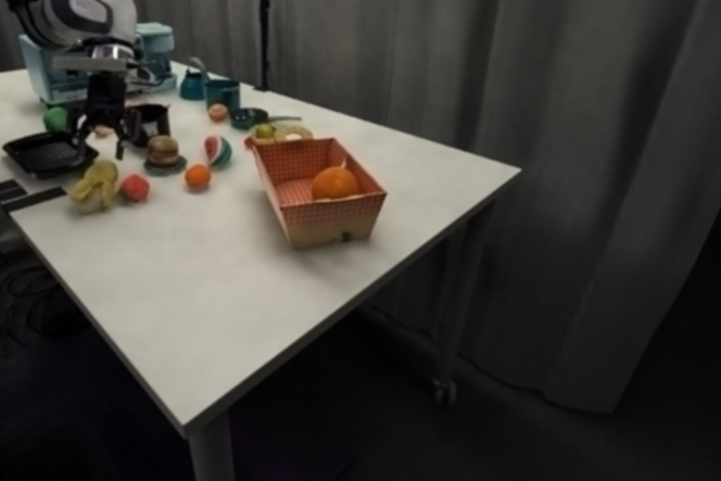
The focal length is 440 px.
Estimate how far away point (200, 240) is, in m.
0.768
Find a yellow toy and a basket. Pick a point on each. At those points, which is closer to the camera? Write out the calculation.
Yellow toy: at (86, 191), depth ≈ 82.6 cm
Basket: at (285, 191), depth ≈ 90.8 cm
Depths: 82.6 < 90.8
Closer to the camera: yellow toy
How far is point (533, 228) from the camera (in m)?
1.185
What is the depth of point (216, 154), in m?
1.006
